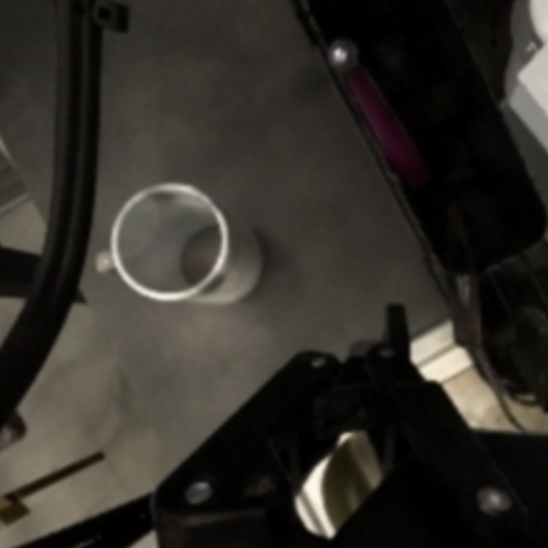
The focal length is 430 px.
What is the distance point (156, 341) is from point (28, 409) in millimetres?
1193

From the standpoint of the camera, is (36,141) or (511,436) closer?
(511,436)

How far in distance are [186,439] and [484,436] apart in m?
0.323

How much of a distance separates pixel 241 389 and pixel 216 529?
0.983 ft

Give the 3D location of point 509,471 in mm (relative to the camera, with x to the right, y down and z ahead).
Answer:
(46, 38, 72)

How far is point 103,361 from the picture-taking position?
135.5 cm

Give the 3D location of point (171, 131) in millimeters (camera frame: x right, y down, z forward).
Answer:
(-73, -118, 408)

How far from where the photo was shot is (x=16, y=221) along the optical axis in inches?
58.04

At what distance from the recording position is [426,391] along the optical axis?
0.289 feet

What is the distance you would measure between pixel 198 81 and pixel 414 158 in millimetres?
261

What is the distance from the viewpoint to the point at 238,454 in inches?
3.26

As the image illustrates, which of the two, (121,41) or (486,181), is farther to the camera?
(121,41)

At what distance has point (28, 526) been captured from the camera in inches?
53.00

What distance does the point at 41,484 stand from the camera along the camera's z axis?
0.549 m

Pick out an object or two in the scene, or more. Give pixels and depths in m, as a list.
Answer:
- cup (223, 263): 0.286 m
- purple utensil (376, 108): 0.181 m

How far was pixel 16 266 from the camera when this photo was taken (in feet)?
2.912

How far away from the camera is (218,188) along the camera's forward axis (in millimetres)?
391
